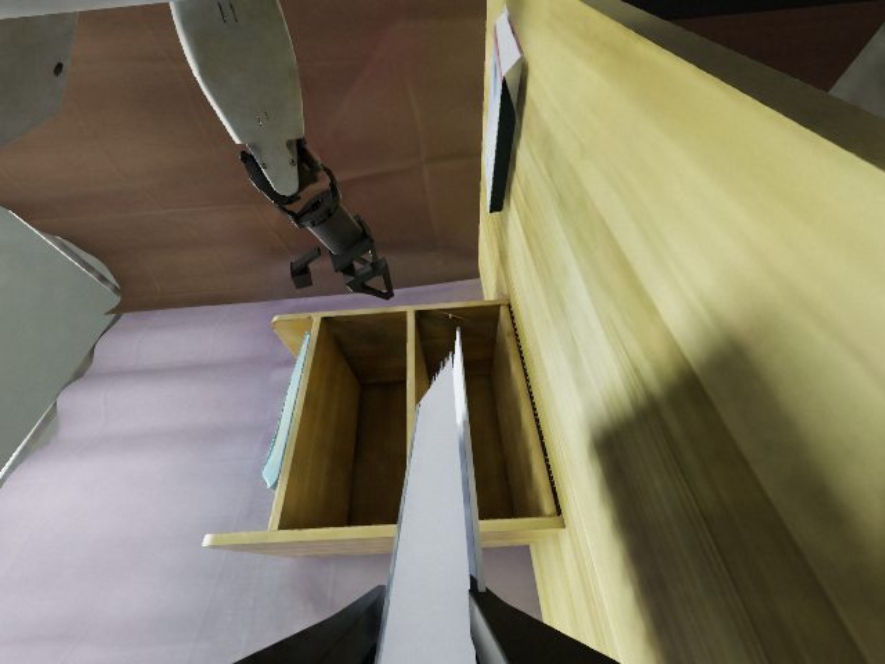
### How much reach is still needed along the approach axis to get level with the light blue album at [275, 450]?
311 mm

### Is the target, point [611, 302], left or right of where the fingers are?
right

### What is the distance that the fingertips are from point [747, 645]?
135 mm

